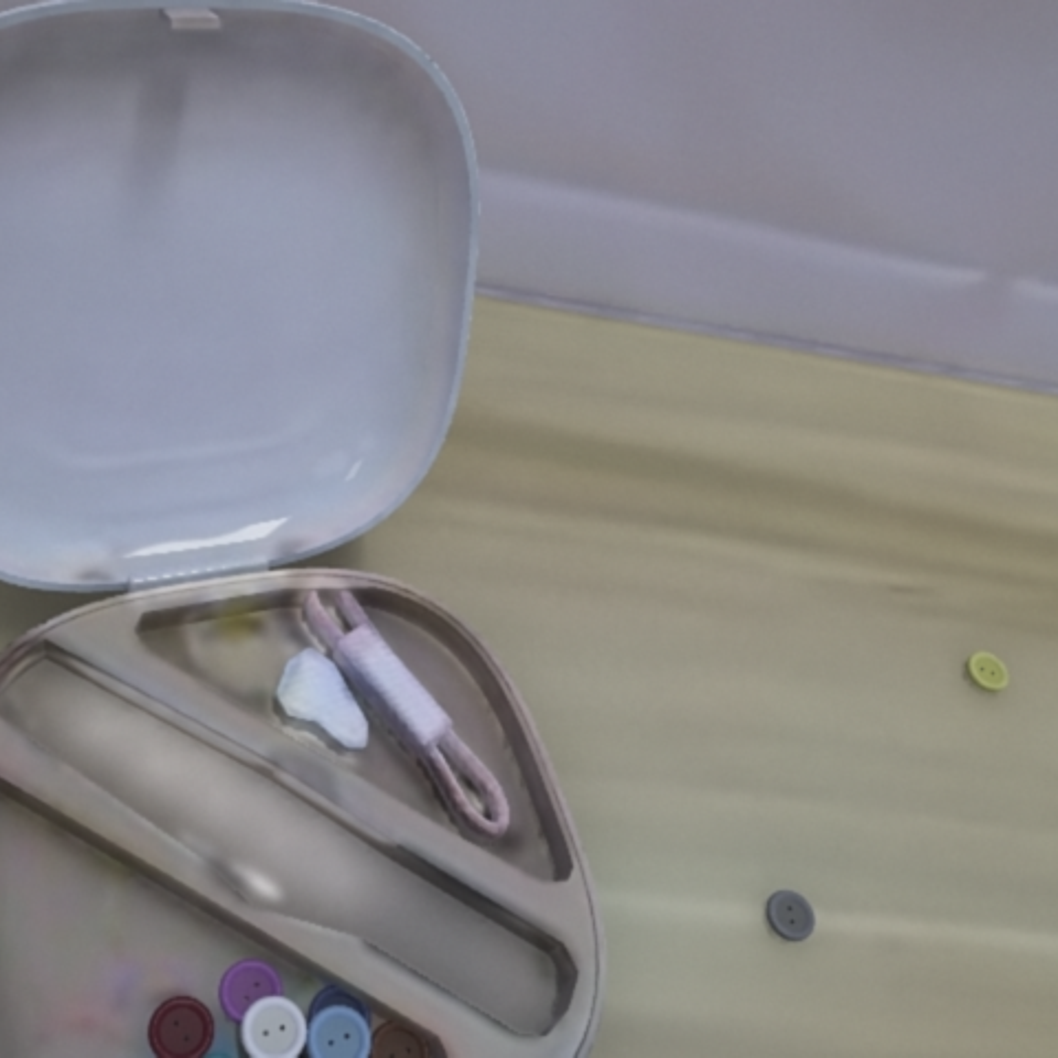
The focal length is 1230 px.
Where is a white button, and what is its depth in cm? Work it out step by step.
Position in the image: (263, 1045)
Opposite edges: (240, 1027), (305, 1027)
Size in the image = 305 − 240 = 65 px
True size ≈ 1.1 cm
Distance = focal length × true size / size in the image = 1230 × 1.1 / 65 = 20.8 cm
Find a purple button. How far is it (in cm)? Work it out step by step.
Position in the image: (272, 984)
Opposite edges: (220, 1004), (274, 969)
Size in the image = √((274 − 220)² + (1004 − 969)²) = 64 px
True size ≈ 1.1 cm
Distance = focal length × true size / size in the image = 1230 × 1.1 / 64 = 21.1 cm
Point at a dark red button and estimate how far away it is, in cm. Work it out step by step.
Position in the image: (159, 1037)
Opposite edges: (147, 1027), (213, 1027)
Size in the image = 213 − 147 = 66 px
True size ≈ 1.1 cm
Distance = focal length × true size / size in the image = 1230 × 1.1 / 66 = 20.5 cm
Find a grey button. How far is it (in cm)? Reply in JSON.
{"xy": [783, 907], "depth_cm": 28.0}
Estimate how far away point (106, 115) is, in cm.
21.9
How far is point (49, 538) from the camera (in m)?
0.255
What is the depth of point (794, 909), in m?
0.280
